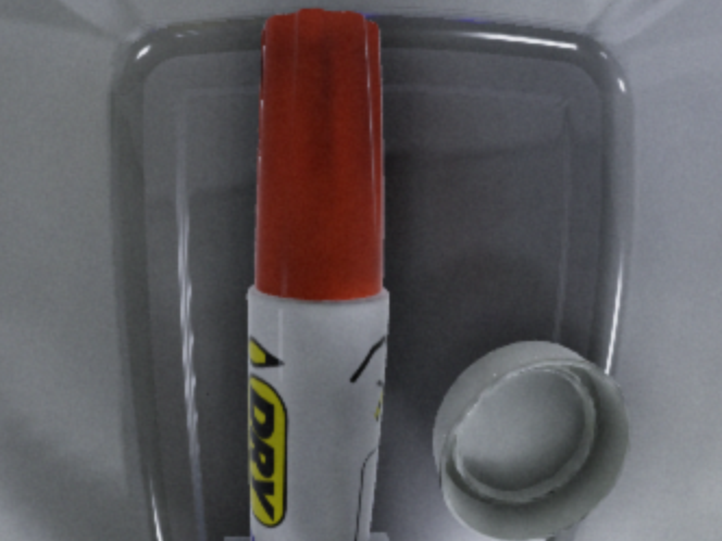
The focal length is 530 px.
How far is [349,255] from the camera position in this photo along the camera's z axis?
0.06 metres

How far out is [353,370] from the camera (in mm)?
64

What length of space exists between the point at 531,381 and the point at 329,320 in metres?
0.04

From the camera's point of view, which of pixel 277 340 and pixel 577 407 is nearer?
pixel 277 340

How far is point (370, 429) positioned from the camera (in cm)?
6.8

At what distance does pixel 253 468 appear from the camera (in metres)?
0.07

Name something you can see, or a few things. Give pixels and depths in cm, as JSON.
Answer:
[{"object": "white cap", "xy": [555, 429], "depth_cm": 8.5}, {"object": "whiteboard marker", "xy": [305, 511], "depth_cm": 6.5}]

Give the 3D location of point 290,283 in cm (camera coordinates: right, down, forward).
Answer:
(-0.8, 0.2, 6.2)

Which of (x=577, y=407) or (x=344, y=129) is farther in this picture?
(x=577, y=407)

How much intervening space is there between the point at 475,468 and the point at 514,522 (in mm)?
12

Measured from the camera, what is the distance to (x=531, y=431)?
0.277 ft

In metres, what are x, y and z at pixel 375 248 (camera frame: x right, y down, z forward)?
(0.002, -0.003, 0.065)

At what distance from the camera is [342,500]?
6.6 centimetres

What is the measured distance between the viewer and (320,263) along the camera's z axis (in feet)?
0.20

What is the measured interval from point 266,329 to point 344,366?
11mm

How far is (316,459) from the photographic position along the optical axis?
6.4cm

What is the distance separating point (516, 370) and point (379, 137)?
37 millimetres
